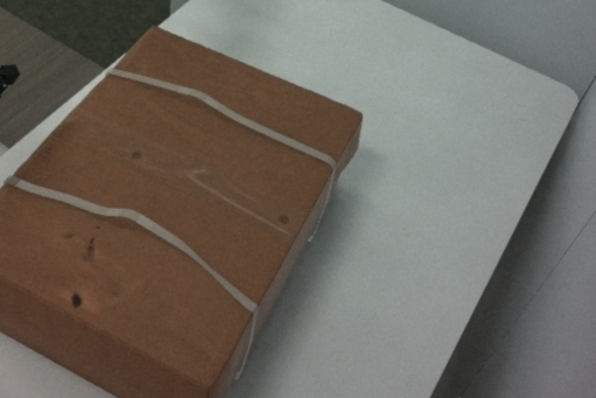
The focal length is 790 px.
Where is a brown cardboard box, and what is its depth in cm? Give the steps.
Pixel: (152, 176)
Edge pixels: (63, 367), (227, 56)
Apparent size = sqrt((227 - 63)^2 + (367 - 56)^2) = 352 px
Actual size ≈ 40.3 cm
Depth = focal length * actual size / apparent size = 790 * 40.3 / 352 = 90.4 cm
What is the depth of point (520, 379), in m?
0.818
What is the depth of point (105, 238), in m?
0.780
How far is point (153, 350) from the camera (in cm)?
70.4
